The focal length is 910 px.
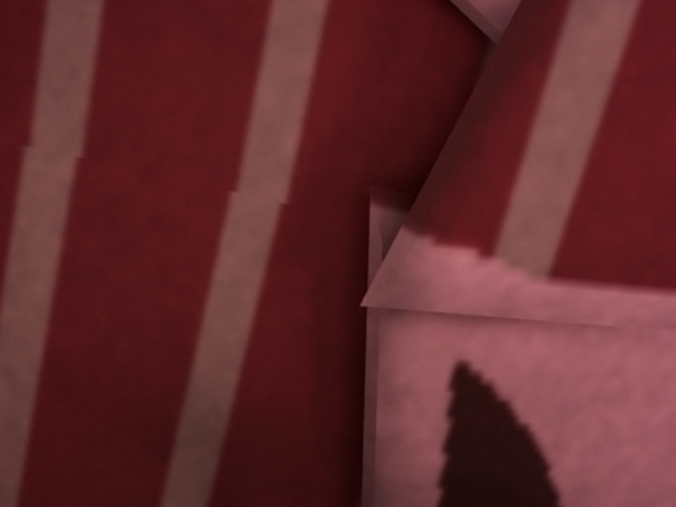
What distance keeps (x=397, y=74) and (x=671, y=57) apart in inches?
1.28

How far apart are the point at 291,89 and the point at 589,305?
0.044m

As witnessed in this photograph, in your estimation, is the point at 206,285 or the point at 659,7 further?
the point at 206,285

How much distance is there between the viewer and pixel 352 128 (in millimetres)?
113

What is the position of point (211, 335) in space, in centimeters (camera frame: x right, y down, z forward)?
(-1.7, 1.1, 12.1)

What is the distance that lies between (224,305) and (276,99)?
0.028 meters

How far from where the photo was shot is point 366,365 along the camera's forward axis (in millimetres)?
111

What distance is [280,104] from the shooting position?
112 millimetres

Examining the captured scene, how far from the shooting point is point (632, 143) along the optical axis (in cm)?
9.7

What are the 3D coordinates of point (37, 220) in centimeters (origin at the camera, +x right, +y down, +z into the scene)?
(-3.8, -0.4, 11.7)

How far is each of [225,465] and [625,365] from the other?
0.056m

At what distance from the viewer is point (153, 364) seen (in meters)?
0.123

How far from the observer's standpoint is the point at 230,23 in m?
0.110

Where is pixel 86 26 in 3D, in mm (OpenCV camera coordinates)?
(-30, -27, 110)

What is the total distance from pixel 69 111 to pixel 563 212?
0.200 ft

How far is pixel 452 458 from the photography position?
115 millimetres

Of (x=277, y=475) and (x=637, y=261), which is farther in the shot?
(x=277, y=475)

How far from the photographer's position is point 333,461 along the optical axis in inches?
4.99

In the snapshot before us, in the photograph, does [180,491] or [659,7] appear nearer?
[659,7]

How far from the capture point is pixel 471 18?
0.107 m

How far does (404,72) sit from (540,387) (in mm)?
43
